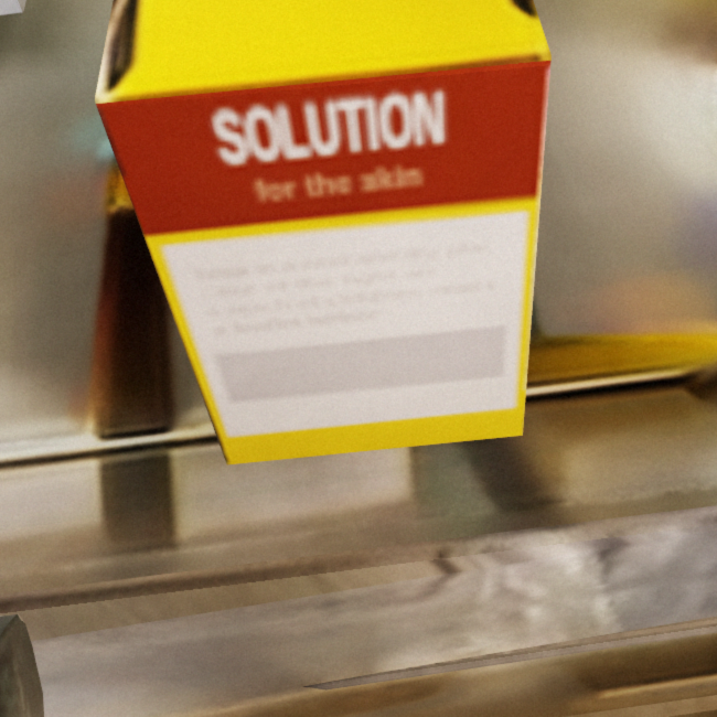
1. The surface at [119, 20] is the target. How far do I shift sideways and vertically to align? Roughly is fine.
Left 1 inch, up 2 inches.
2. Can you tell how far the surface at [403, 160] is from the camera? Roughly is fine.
5 inches.
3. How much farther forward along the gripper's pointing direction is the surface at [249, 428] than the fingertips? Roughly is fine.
3 inches.
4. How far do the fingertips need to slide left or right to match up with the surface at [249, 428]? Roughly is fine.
Left 1 inch.
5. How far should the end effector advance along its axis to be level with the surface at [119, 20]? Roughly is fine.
2 inches.
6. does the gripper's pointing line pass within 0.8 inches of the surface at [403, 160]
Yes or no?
No.
